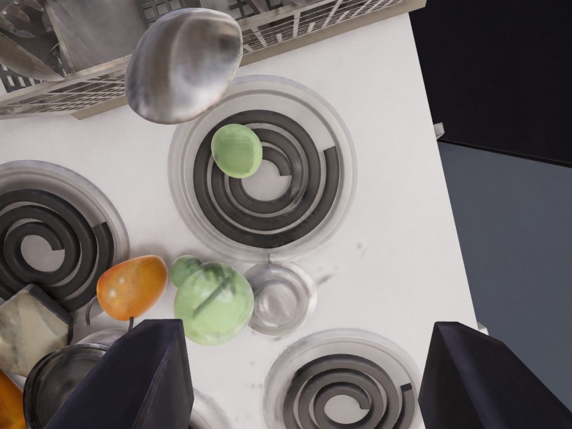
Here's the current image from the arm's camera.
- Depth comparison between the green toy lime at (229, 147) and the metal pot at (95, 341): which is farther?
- the metal pot
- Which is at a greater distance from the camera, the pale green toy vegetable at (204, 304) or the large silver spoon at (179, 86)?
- the pale green toy vegetable
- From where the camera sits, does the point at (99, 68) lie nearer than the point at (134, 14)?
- yes
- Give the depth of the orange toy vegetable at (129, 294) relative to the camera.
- 0.247m
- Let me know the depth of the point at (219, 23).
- 0.118m
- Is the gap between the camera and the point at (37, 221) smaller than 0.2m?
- no
